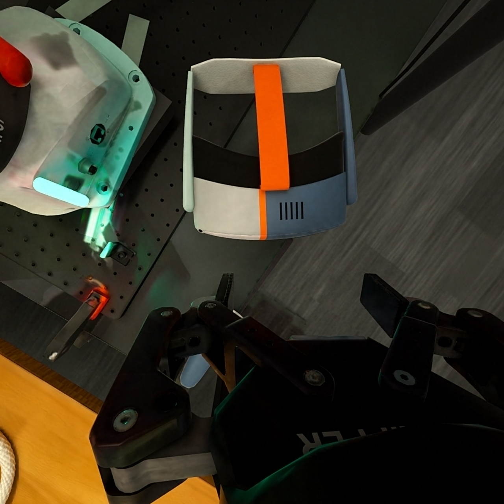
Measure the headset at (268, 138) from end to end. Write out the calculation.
Physical size ≈ 17.6 cm
Edges: (268, 59), (270, 239)
Size in the image = √((270 − 268)² + (239 − 59)²) = 180 px
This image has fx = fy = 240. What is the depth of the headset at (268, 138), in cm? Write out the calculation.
Distance = focal length × physical size / size in the image = 240 × 17.6 / 180 = 23.5 cm
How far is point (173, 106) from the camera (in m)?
0.30
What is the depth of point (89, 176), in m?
0.28
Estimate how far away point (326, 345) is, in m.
0.09
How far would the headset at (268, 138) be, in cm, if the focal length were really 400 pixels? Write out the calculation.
Distance = focal length × physical size / size in the image = 400 × 17.6 / 180 = 39.1 cm
